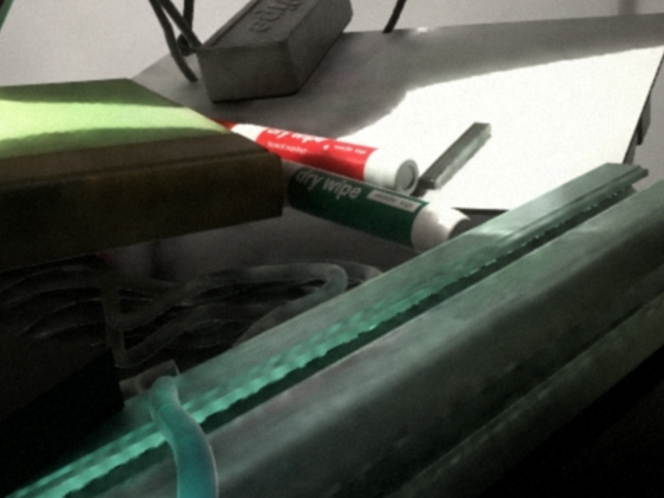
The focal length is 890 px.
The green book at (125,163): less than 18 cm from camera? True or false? false
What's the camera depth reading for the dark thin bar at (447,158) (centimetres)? 34.1
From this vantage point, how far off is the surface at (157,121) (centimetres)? 35.3
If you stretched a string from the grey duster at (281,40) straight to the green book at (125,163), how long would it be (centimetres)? 16.0
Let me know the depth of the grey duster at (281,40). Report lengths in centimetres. 43.5
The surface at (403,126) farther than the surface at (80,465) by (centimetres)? 23.8
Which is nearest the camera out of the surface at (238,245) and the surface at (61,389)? surface at (61,389)
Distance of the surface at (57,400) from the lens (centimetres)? 15.0
